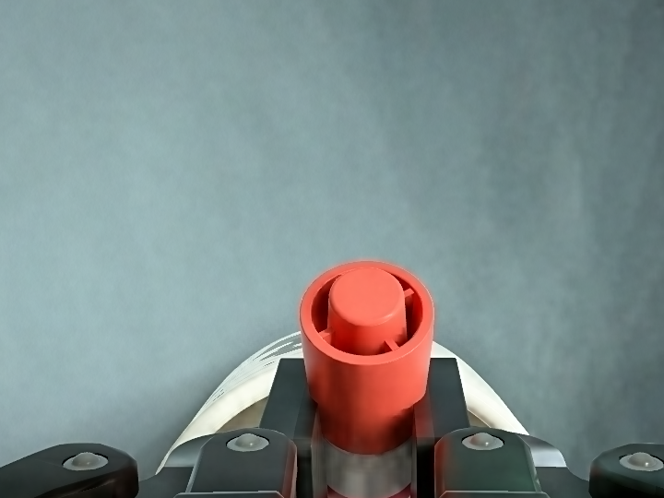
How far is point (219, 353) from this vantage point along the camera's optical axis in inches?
12.62

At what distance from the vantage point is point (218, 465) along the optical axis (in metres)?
0.130

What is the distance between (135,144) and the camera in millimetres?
319

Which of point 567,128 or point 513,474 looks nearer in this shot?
point 513,474

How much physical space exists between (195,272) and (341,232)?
4.4cm

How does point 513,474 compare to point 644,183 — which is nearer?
point 513,474

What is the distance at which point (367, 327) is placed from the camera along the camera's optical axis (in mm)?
144

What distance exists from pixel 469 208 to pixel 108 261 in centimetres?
10.5

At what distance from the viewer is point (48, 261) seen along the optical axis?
0.320m

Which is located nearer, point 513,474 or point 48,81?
point 513,474

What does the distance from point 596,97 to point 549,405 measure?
0.090m

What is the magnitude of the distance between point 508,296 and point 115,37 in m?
0.134

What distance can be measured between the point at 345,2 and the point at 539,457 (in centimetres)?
20.0

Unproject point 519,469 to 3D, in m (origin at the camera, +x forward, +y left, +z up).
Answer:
(0.126, -0.022, -0.025)

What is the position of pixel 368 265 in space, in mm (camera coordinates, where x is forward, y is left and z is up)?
(155, -5, -2)

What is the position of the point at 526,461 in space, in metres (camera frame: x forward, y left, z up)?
(0.128, -0.023, -0.025)

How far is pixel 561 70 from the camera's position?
316 millimetres

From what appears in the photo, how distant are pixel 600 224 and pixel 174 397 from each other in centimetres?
13.3

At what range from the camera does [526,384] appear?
1.043ft

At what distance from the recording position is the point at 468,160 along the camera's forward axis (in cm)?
31.8

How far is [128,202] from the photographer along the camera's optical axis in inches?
12.58
